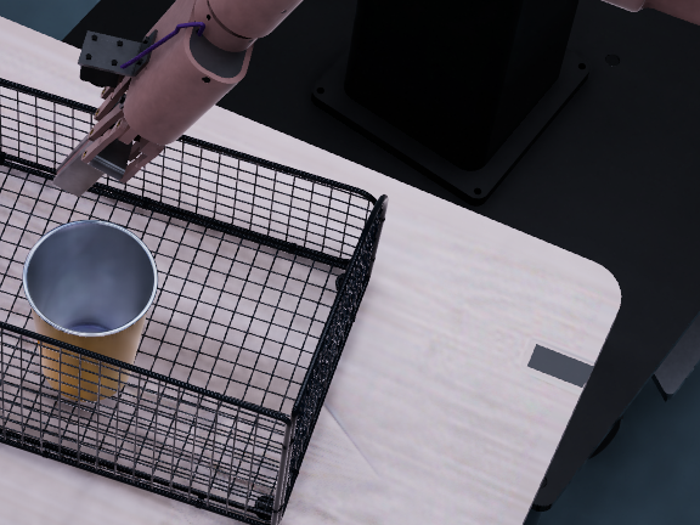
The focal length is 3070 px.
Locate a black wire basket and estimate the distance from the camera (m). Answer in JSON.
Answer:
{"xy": [353, 289], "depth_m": 2.002}

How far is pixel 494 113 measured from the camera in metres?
2.465

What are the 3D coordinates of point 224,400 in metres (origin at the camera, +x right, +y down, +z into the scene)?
(-0.076, 0.083, 1.850)

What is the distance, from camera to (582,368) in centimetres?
207.2

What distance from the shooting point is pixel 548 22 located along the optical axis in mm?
2445

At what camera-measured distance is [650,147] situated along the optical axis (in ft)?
8.452

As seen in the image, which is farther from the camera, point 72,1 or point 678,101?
point 72,1

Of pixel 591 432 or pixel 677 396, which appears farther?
pixel 677 396

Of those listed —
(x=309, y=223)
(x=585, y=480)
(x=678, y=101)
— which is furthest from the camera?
(x=585, y=480)

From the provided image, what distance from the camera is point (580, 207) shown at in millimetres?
2539

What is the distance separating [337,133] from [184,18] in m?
0.727

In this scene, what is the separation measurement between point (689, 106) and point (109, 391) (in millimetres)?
772

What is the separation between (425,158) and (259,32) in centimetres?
73.8

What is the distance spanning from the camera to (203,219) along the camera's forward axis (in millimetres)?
2094

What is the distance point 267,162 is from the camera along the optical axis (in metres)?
2.009

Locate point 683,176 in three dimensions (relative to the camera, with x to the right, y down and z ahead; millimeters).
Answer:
(278, -72, 2564)

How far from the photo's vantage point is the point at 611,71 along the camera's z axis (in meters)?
2.613

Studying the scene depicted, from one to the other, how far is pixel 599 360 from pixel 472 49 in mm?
275
